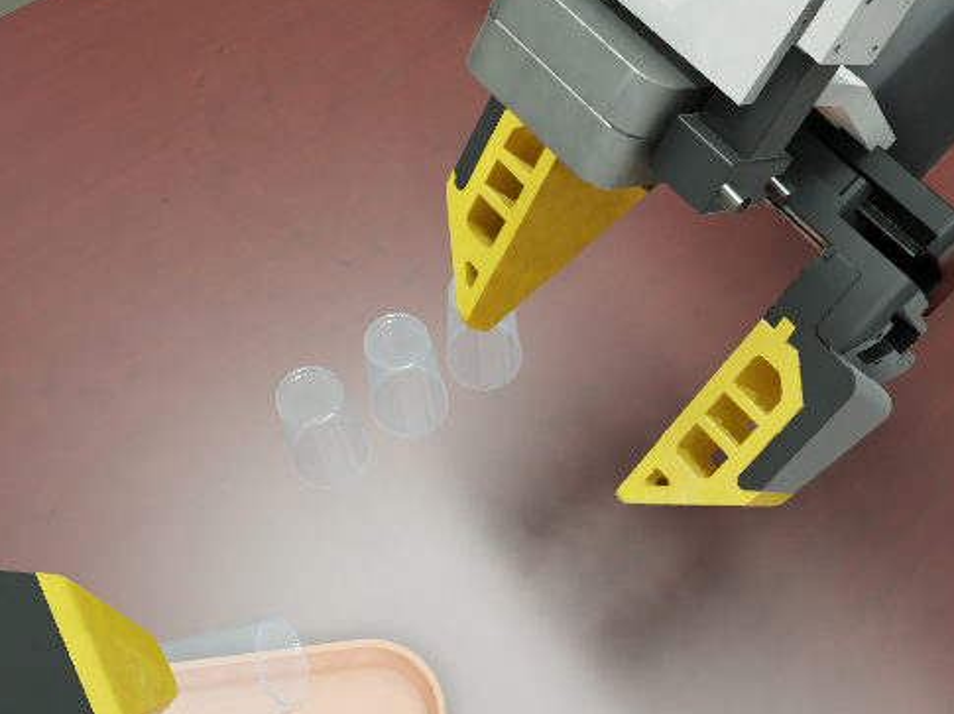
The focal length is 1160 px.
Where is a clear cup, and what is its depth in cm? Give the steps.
Pixel: (390, 341)
Opposite edges: (367, 379), (440, 372)
Size in the image = sqrt((440 - 367)^2 + (379 - 372)^2) = 73 px
Actual size ≈ 2.7 cm
Depth = focal length * actual size / size in the image = 1160 * 2.7 / 73 = 42.9 cm
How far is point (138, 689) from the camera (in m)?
0.228
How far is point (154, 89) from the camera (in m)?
0.533
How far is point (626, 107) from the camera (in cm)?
19.5
